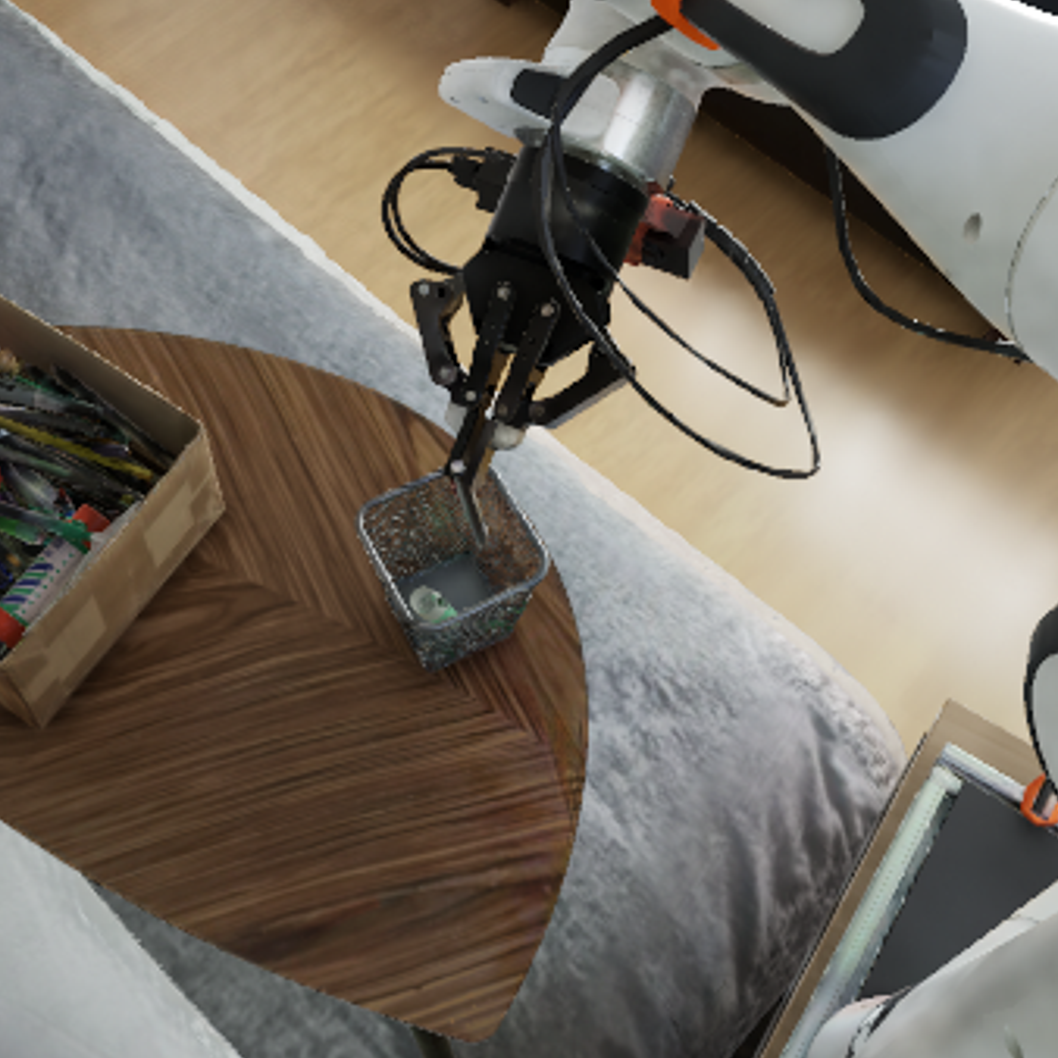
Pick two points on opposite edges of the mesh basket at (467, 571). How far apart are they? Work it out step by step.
Physical span ≈ 10.1 cm
Edges: (385, 593), (528, 525)
Span in the image = sqrt((528 - 385)^2 + (593 - 525)^2) = 158 px
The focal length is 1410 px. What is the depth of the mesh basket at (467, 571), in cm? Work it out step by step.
Depth = focal length * physical span / span in the image = 1410 * 10.1 / 158 = 90.1 cm
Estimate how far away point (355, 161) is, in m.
2.46
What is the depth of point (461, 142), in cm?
248.2
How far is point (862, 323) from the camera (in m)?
2.26
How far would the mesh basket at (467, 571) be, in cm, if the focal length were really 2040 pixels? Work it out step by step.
Depth = focal length * physical span / span in the image = 2040 * 10.1 / 158 = 130.4 cm
